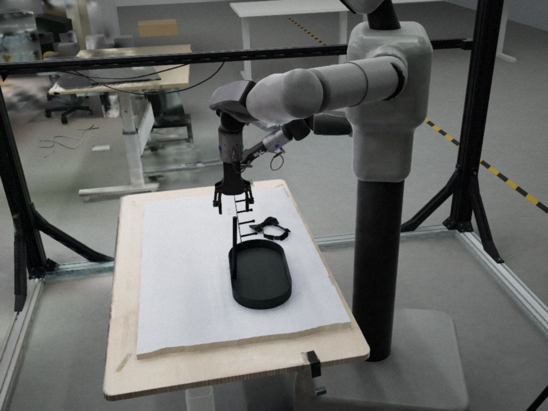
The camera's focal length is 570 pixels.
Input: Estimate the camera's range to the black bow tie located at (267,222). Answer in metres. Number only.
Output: 1.81
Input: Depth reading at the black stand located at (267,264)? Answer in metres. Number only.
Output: 1.61
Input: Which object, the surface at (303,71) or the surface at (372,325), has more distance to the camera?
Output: surface at (372,325)
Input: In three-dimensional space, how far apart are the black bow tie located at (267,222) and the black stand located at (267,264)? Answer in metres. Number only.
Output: 0.23
